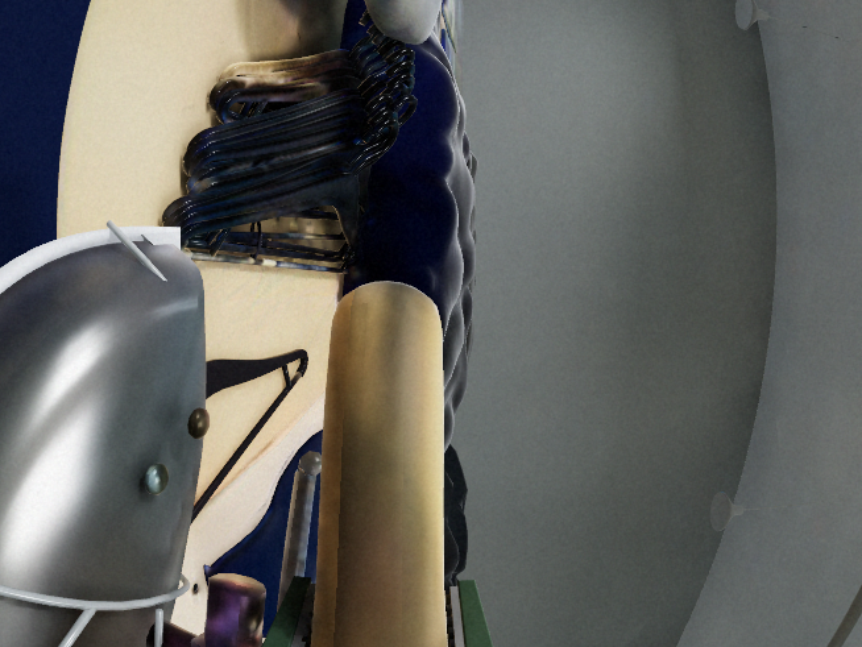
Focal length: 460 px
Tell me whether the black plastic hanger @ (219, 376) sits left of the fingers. yep
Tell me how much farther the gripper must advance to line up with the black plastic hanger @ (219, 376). about 25.0cm
